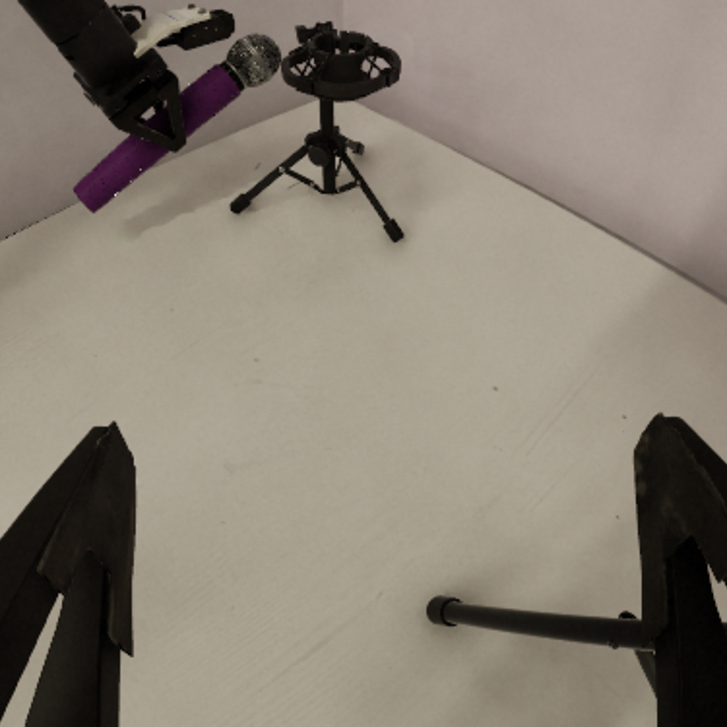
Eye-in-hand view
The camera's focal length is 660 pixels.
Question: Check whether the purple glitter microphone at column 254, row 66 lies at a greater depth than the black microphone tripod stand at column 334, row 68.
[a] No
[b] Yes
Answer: [b] Yes

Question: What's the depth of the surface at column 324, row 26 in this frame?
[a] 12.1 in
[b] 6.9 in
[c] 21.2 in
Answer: [c] 21.2 in

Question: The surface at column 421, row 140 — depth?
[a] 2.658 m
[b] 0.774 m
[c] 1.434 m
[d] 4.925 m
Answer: [b] 0.774 m

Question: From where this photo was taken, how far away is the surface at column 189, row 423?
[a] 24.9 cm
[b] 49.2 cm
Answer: [b] 49.2 cm

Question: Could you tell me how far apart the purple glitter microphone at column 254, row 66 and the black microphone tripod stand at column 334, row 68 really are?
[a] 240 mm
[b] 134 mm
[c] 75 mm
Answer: [b] 134 mm

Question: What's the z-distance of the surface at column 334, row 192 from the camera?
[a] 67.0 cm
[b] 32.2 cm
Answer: [a] 67.0 cm

